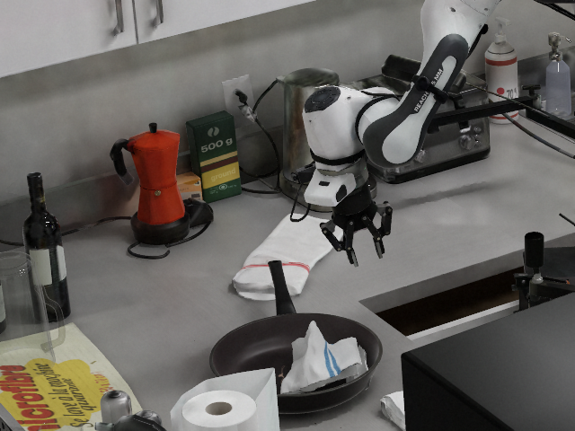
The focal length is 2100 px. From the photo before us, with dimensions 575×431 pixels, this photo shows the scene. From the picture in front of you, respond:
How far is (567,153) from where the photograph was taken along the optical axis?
4.517m

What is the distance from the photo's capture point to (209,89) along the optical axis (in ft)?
14.873

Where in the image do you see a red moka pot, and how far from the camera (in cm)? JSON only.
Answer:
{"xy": [166, 194], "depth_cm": 434.5}

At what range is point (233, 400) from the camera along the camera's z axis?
3199mm

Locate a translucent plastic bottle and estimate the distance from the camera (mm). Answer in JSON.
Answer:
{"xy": [562, 102], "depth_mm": 4832}

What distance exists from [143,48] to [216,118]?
0.734 feet

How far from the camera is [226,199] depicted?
456.7 cm

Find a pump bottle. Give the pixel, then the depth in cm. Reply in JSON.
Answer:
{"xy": [502, 64], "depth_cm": 477.8}

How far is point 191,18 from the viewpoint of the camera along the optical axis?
4087 mm

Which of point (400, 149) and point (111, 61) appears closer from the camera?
point (400, 149)

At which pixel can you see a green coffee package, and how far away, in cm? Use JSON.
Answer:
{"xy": [218, 132], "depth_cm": 450.2}

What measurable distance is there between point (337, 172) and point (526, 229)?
2.491 feet

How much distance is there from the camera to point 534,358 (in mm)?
2104

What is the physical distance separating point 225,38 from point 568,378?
8.323ft

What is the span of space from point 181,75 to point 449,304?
75.4cm

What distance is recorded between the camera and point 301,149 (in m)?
4.498

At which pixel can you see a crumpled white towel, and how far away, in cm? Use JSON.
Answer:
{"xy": [314, 349], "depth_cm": 374.8}

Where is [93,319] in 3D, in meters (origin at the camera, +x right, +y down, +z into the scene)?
(-0.377, 0.202, 4.093)

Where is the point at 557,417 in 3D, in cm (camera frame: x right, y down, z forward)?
(25.7, 19.3, 199.9)

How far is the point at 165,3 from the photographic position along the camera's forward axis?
4048 millimetres

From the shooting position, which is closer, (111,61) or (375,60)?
(111,61)

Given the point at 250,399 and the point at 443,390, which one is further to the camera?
the point at 250,399
